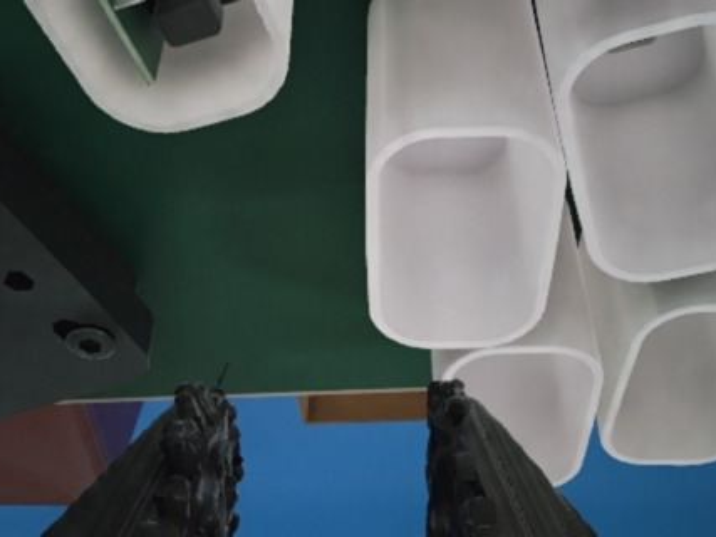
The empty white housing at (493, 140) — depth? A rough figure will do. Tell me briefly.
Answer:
Close to 7 inches.
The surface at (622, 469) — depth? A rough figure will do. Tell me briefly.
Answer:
Close to 67 inches.
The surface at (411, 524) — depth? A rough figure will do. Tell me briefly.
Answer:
Close to 72 inches.
